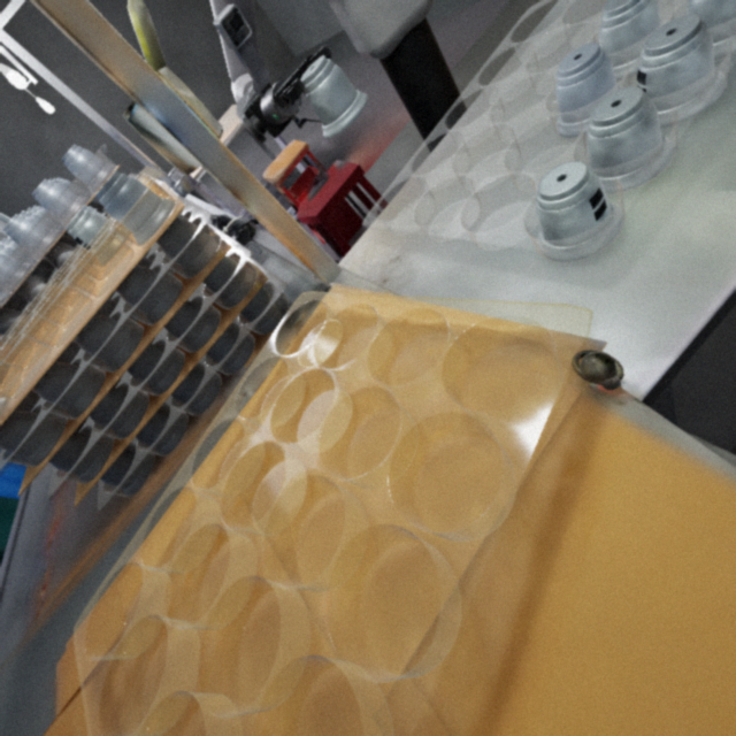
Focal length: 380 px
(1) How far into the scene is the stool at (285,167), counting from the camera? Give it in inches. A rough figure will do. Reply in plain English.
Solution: Seen from the camera, the stool at (285,167) lies at a depth of 81 in.
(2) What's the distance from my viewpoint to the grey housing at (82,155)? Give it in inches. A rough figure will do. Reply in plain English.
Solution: The distance between the lens and the grey housing at (82,155) is 35 in.
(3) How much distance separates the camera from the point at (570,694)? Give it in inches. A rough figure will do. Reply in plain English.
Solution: The point at (570,694) has a depth from the camera of 9 in.
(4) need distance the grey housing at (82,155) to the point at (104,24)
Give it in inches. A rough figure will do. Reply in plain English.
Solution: From the grey housing at (82,155) to the point at (104,24) it is 24 in.
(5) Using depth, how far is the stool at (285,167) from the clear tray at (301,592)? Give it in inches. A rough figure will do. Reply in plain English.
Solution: A string stretched from the stool at (285,167) to the clear tray at (301,592) would measure 86 in.
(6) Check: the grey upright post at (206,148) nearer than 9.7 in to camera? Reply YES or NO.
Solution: NO
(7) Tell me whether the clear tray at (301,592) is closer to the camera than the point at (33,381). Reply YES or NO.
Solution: YES
